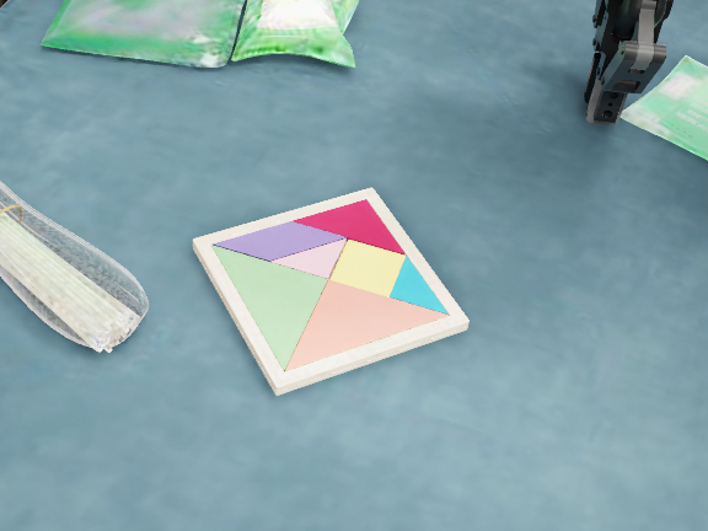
I'd like the distance from the camera to the purple parallelogram tangram block at x=248, y=243.

0.715 meters.

Estimate the camera's range to pixel x=314, y=386.

0.657 meters.

How much distance separates the camera from the large orange tangram triangle at x=322, y=336?

0.671 meters.

What distance is pixel x=570, y=119 from the camera at?

0.830 meters.

What's the distance from my viewpoint to the tangram puzzle tray at x=371, y=352?

0.666 meters.

Estimate how far from the lens the yellow square block at x=363, y=274 is.

0.705 meters.

Please tell me the depth of the red triangle tangram block at x=349, y=221 as seen from the camera.

0.734 meters.

